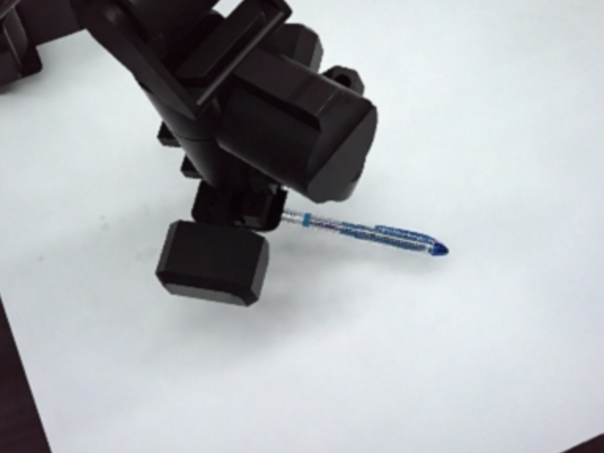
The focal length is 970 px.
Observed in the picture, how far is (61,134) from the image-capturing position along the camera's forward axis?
0.728 meters

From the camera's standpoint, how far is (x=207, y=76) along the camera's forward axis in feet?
1.492

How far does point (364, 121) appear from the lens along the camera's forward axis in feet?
1.564

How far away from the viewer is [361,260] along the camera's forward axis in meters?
0.698

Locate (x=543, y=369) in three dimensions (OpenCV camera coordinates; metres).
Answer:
(0.167, 0.098, 0.673)

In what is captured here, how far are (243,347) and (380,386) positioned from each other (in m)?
0.098

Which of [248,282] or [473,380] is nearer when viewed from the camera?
[248,282]

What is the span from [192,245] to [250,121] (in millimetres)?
125

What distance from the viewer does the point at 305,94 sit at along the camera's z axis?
0.447 metres

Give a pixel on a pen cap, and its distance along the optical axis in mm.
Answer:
(402, 239), 667 mm

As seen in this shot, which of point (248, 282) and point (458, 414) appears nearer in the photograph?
point (248, 282)

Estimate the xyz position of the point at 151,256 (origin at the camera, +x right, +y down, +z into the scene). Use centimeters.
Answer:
(-10.9, 2.2, 69.4)

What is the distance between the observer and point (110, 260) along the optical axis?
0.692 m

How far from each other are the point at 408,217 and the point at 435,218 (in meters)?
0.020

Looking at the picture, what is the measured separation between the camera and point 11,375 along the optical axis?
4.338 ft

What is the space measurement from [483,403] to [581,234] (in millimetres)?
148

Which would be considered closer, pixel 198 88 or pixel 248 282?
pixel 198 88

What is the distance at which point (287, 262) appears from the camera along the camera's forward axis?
696 millimetres
